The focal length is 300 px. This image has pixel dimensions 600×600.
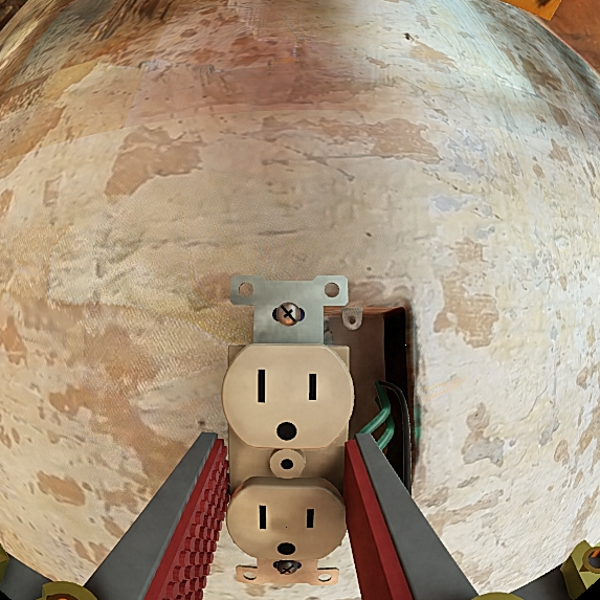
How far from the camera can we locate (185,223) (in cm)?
14.9

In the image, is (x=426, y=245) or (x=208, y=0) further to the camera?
(x=208, y=0)

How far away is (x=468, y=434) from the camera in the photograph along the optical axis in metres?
0.134

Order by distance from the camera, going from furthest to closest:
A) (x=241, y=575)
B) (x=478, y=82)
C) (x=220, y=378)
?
(x=478, y=82) > (x=220, y=378) > (x=241, y=575)

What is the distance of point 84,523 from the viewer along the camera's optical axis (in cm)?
12.8

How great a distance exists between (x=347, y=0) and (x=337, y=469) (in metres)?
0.327

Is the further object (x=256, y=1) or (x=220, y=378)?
(x=256, y=1)

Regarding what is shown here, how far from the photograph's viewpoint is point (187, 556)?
3.9cm

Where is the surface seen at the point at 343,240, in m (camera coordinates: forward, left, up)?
(0.146, -0.022, 0.029)

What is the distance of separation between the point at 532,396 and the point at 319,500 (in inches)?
5.62

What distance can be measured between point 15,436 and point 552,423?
13.85 inches

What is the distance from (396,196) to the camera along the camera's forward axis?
149mm

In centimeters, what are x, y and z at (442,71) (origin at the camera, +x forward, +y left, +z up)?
(16.0, -10.7, 16.2)

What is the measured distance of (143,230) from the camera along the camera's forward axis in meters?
0.149

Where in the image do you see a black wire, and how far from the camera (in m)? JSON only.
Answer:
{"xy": [398, 390], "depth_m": 0.142}

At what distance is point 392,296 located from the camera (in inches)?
5.65

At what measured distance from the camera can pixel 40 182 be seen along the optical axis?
155 mm

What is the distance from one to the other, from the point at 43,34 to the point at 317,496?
0.557 meters
